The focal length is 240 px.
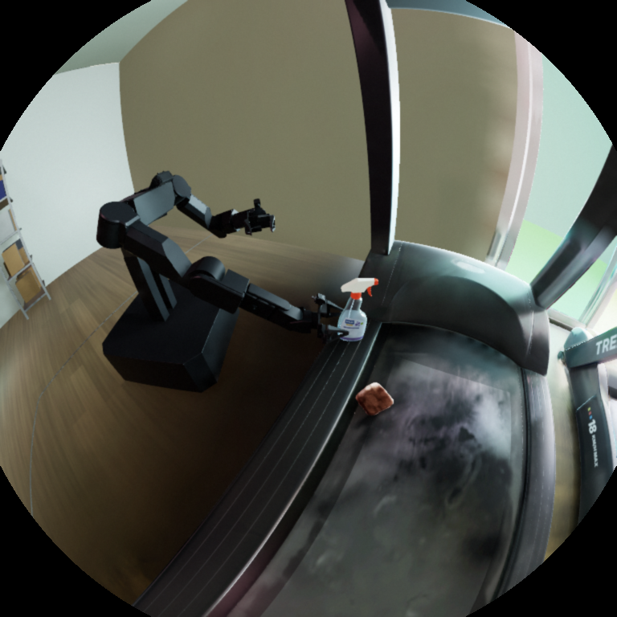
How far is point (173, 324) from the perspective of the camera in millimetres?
964

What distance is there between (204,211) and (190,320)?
1.711 feet

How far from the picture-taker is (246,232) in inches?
36.93

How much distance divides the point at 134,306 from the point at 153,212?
2.149 ft

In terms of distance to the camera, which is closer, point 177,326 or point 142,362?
point 142,362

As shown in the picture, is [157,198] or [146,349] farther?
[146,349]

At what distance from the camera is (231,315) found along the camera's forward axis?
120.6cm

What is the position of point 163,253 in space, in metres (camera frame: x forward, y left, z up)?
(0.582, 0.414, 0.157)

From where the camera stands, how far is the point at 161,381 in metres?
0.895

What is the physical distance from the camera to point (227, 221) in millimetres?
1093

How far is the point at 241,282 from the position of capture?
695 mm

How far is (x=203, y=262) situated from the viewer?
654mm

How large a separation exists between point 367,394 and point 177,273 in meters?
0.659

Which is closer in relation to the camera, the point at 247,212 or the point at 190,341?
the point at 190,341

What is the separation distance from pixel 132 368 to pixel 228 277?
0.688 meters

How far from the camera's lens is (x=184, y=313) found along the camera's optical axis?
1.019 meters

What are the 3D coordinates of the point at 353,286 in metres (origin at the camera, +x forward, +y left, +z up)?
(0.684, -0.132, 0.064)
